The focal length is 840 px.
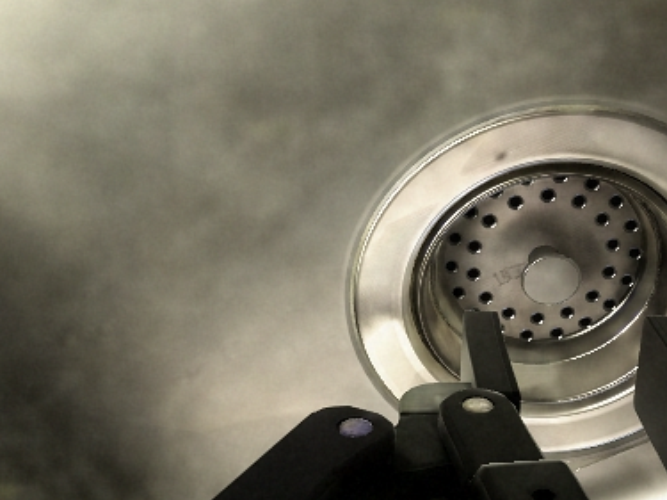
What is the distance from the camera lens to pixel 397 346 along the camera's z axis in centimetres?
24.8

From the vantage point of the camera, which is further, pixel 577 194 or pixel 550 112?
pixel 577 194

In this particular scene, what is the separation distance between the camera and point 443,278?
10.42 inches

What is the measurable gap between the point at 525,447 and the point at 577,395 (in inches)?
6.13

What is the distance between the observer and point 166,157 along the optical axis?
22.3 cm

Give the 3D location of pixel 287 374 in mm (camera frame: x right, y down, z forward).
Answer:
(-14, 38, 253)

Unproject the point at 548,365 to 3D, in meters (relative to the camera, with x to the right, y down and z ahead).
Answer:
(0.071, 0.038, 0.268)

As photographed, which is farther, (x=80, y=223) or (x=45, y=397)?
(x=45, y=397)

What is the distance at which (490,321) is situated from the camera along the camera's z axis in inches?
6.18

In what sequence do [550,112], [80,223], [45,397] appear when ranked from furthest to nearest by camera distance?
1. [45,397]
2. [80,223]
3. [550,112]

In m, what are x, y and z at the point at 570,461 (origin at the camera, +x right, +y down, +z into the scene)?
(0.077, 0.069, 0.263)

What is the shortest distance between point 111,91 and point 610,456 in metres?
0.181

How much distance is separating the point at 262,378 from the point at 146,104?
0.087 metres

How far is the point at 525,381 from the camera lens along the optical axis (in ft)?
0.862

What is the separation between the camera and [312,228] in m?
0.230

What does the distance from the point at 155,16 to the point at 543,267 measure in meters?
0.126

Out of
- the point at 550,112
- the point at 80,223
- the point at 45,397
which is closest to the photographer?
the point at 550,112

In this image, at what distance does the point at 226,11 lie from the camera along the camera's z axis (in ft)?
0.668

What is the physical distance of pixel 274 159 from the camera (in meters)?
0.221

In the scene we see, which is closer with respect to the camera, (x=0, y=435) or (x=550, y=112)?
(x=550, y=112)

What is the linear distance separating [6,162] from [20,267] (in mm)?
31

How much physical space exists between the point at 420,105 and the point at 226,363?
0.097 m

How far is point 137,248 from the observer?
23.6 cm
